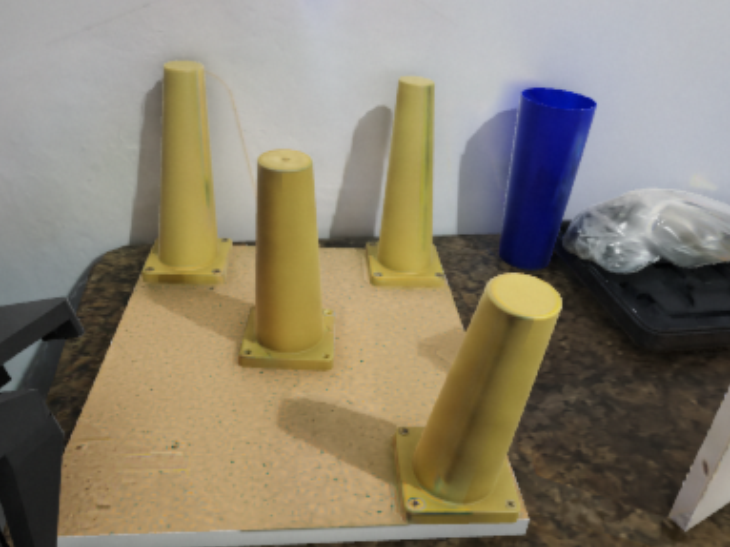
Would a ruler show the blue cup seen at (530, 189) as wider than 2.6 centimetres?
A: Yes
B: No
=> A
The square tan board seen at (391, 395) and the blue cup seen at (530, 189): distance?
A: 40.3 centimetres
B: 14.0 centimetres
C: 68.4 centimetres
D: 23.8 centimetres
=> D
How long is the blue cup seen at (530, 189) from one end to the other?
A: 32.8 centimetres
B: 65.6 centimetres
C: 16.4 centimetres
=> C
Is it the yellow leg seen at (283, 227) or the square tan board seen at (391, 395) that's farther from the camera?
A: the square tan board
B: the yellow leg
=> A
